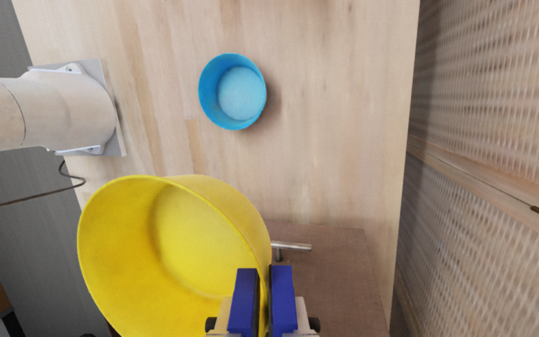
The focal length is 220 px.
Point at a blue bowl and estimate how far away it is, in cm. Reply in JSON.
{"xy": [229, 88], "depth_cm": 39.6}
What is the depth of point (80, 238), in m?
0.127
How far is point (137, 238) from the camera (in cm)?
15.8
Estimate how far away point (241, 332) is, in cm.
8.3
